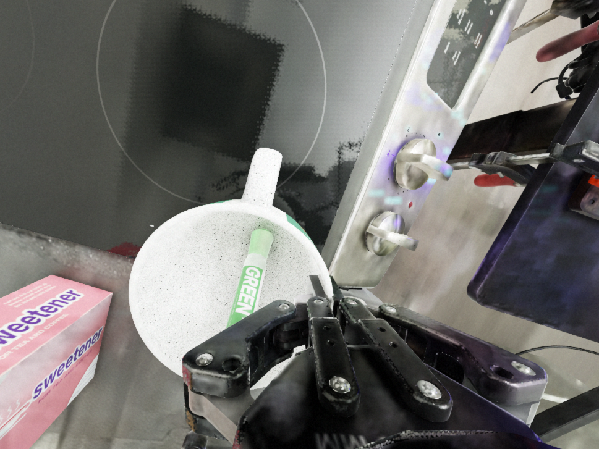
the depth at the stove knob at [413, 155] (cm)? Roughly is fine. approx. 24 centimeters
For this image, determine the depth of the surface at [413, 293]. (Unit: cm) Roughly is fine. approx. 136 centimeters
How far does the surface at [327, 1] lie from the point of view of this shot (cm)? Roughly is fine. approx. 22 centimeters
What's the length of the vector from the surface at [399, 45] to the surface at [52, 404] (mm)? approx. 467 millimeters
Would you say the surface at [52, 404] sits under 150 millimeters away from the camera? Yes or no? no
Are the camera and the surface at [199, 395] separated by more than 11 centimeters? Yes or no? no
